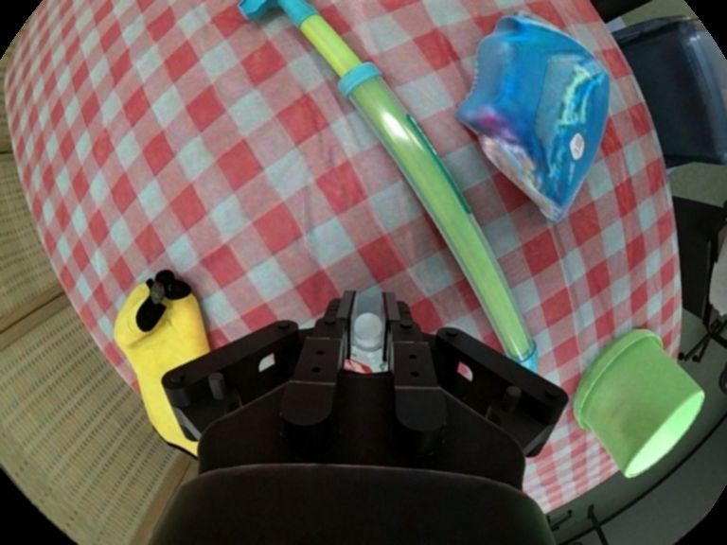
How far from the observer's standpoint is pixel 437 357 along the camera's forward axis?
0.356 ft

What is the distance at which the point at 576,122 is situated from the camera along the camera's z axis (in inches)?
5.50

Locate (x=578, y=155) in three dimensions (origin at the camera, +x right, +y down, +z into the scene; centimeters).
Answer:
(14.7, -8.0, 14.9)

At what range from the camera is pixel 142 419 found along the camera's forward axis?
0.465 metres

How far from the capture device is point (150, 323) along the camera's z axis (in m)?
0.186

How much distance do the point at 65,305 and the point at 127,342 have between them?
471 millimetres

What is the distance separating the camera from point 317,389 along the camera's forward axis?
0.067 meters

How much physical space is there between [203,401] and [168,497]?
0.656 meters

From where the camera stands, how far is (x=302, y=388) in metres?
0.067

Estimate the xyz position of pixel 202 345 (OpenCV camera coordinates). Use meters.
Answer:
(-0.149, 0.068, 0.234)

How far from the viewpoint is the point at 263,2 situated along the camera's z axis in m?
0.136

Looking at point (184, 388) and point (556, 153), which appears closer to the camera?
point (184, 388)

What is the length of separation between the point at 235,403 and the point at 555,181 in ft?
0.651

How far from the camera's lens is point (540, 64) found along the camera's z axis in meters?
0.130

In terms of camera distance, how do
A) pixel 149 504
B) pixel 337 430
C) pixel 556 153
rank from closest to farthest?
1. pixel 337 430
2. pixel 556 153
3. pixel 149 504

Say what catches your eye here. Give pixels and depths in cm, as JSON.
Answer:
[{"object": "green bucket", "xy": [656, 393], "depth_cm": 15.8}, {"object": "water pump", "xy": [363, 89], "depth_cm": 15.6}, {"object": "blue pack", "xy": [541, 141], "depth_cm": 14.3}]

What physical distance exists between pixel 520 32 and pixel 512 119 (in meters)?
0.074

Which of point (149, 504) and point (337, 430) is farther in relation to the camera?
point (149, 504)
